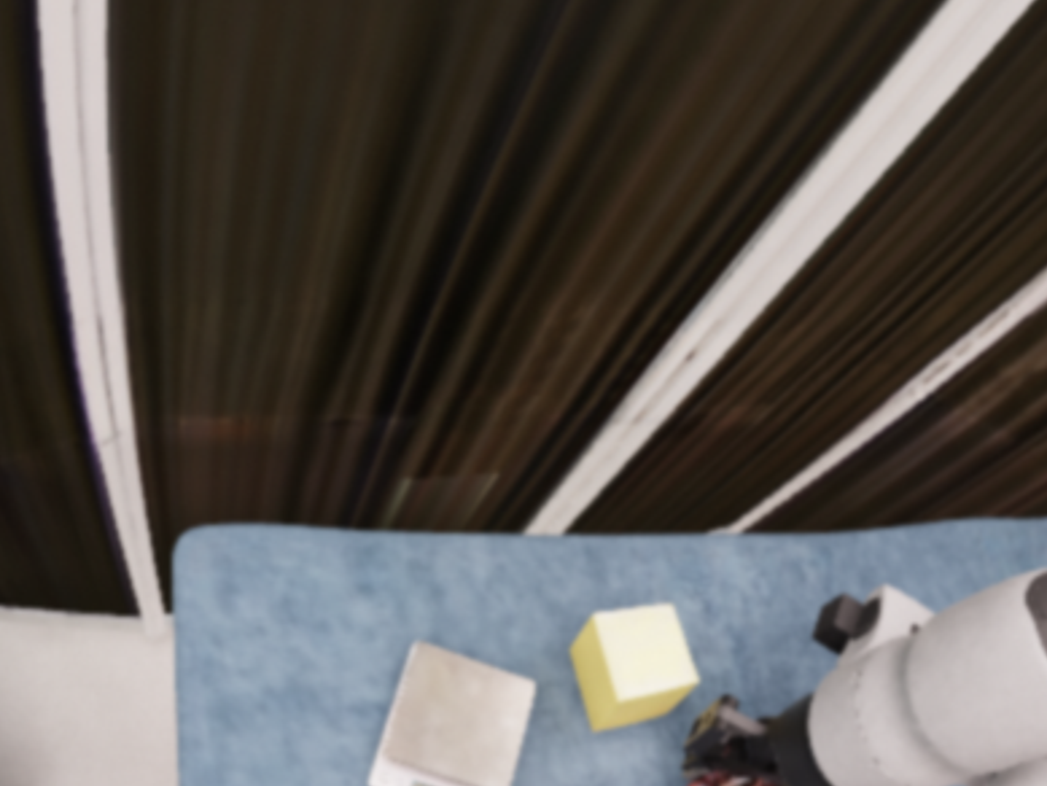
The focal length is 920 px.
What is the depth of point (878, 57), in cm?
57.2
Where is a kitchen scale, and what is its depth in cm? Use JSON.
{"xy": [475, 711], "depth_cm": 67.9}
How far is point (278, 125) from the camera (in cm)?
50.6
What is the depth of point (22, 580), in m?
1.022
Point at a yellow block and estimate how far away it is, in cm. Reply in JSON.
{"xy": [633, 660], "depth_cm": 69.8}
